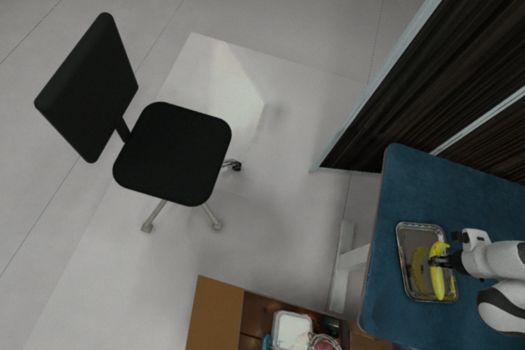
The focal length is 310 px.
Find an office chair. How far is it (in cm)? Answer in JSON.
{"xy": [181, 160], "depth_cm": 140.2}
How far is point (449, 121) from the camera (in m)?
1.430
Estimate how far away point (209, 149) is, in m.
1.443
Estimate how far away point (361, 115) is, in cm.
142.5
